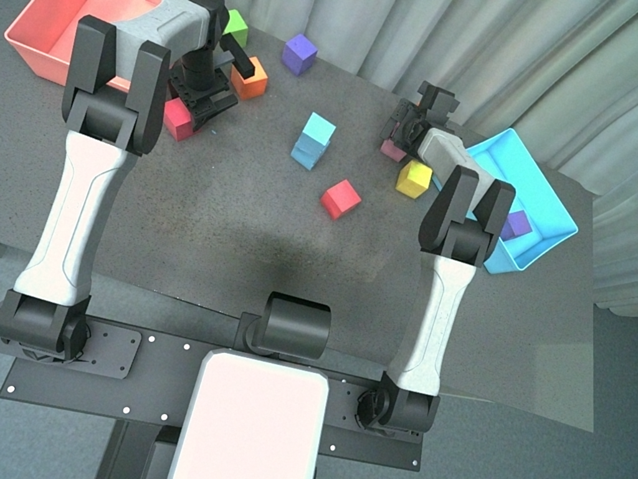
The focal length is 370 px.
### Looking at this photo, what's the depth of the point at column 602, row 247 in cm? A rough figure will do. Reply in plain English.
Roughly 149cm from the viewpoint.

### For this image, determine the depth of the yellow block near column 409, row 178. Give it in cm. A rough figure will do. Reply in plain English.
Around 90cm.

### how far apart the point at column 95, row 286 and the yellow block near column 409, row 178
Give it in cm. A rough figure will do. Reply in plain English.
It comes to 119cm.

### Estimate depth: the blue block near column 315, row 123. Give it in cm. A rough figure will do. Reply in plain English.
Approximately 80cm.

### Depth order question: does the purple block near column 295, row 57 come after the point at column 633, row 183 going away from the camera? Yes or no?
no

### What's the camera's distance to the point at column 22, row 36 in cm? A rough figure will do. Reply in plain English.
Close to 72cm.

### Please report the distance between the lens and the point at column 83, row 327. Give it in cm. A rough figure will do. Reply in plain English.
48cm from the camera.

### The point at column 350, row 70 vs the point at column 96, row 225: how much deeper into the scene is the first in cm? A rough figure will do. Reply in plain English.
58cm farther.

